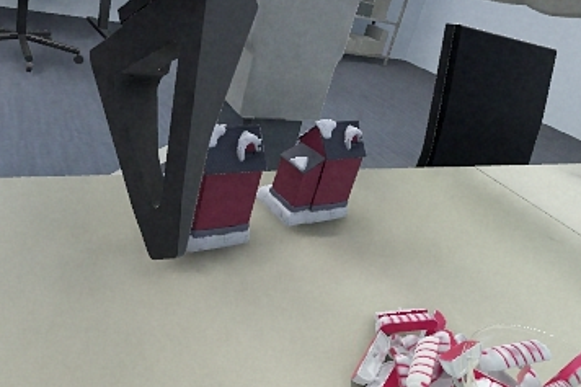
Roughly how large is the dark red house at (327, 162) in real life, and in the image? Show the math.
Actual size: about 13.7 cm
Opposite edges: (287, 226), (354, 121)
Size in pixels = sqrt((354 - 287)^2 + (226 - 121)^2) = 125 px
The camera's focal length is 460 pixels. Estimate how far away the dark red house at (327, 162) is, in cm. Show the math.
Depth = focal length * actual size / size in pixels = 460 * 13.7 / 125 = 50.4 cm
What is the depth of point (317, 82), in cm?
82.3
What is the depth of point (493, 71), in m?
1.371
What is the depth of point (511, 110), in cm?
145.2
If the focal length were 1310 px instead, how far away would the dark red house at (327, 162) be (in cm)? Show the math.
Depth = focal length * actual size / size in pixels = 1310 * 13.7 / 125 = 143.6 cm
